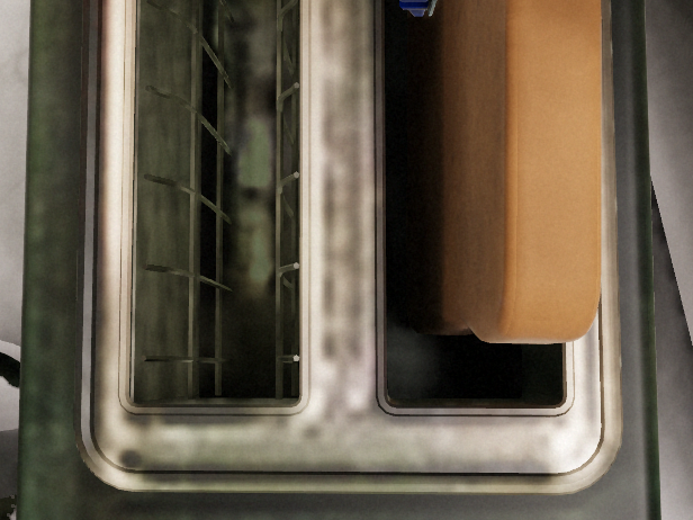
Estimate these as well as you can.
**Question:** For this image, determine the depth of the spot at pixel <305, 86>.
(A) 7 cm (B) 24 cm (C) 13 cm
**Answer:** (B) 24 cm

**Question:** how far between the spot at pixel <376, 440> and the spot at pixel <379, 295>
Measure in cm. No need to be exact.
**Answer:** 3 cm

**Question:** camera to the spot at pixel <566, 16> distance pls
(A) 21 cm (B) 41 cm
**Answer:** (A) 21 cm

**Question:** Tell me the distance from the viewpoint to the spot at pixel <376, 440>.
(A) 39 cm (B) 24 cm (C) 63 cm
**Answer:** (B) 24 cm

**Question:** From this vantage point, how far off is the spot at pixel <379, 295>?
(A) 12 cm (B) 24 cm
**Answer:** (B) 24 cm

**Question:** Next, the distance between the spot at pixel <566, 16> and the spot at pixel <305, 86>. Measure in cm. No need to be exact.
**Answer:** 6 cm

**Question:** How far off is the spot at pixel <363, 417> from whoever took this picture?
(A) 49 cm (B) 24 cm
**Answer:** (B) 24 cm

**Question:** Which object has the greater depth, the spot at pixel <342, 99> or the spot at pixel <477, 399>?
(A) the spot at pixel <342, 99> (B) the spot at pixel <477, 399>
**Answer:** (B) the spot at pixel <477, 399>

